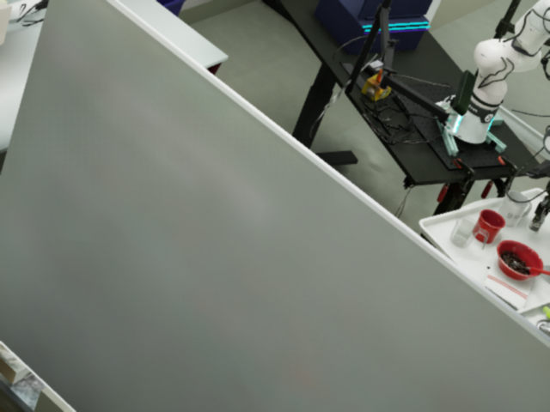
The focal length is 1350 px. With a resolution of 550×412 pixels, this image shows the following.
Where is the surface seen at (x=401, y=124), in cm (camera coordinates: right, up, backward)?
(44.2, 28.3, -470.6)

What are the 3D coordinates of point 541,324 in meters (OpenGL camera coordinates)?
(0.825, -0.366, -4.179)

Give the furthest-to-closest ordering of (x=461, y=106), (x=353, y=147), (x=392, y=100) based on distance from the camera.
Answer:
(x=353, y=147) → (x=392, y=100) → (x=461, y=106)

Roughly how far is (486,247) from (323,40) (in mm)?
1048

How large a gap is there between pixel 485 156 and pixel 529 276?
23.24 inches

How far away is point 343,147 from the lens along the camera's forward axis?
5.918 meters

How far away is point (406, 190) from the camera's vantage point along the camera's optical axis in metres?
5.828

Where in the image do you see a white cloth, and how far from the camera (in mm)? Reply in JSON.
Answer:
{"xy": [502, 286], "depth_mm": 4271}

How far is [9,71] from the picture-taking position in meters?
4.277

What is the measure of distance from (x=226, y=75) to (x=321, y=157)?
66.3 cm

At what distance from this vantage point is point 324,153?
571.5 centimetres

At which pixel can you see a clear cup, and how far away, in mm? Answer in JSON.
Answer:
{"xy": [466, 236], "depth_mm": 4325}

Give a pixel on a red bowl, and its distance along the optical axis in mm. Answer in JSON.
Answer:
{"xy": [526, 255], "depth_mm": 4404}

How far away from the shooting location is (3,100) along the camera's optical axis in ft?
13.630

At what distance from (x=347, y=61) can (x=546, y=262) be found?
1045mm

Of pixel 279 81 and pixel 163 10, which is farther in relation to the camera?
pixel 279 81

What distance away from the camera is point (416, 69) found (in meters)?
5.020

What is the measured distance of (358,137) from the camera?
601.6cm

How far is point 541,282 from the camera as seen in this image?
4381mm

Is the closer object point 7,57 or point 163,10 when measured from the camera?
point 7,57
